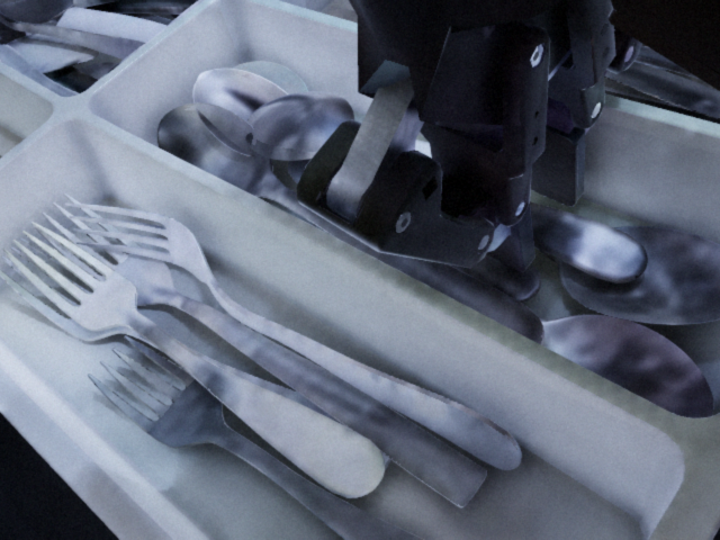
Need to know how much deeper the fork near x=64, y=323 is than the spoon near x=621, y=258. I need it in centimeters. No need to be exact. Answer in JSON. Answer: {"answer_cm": 5}
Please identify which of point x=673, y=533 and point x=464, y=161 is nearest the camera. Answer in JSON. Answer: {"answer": "point x=673, y=533"}
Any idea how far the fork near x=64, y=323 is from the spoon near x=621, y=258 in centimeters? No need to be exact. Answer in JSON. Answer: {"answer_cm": 20}
